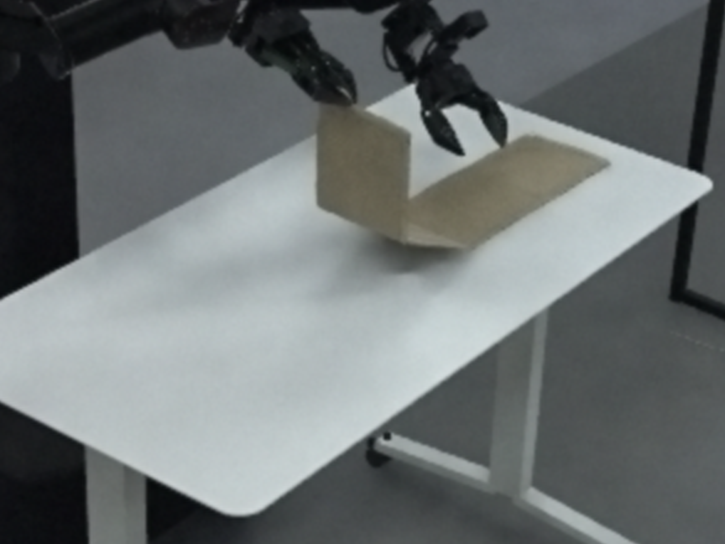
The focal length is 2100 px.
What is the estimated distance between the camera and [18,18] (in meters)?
2.82

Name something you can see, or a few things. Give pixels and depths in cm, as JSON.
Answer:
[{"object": "beige towel", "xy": [493, 184], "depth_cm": 333.2}]

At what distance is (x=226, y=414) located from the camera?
2.75m

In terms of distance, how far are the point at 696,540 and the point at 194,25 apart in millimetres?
1518

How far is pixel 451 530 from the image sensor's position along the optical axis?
12.598 ft

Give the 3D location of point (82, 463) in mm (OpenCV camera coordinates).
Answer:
(-454, 313, 3457)

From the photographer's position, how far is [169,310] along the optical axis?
9.753ft

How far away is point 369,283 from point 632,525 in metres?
1.05

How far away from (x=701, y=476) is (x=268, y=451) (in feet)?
5.09

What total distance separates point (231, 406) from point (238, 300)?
0.891 feet

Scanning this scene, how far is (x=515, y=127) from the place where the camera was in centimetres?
352.6

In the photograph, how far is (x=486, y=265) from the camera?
122.66 inches

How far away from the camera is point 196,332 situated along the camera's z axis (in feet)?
9.59

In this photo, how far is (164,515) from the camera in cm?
364.4

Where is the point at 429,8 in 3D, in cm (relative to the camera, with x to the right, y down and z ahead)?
(10.6, -41.8, 334.4)
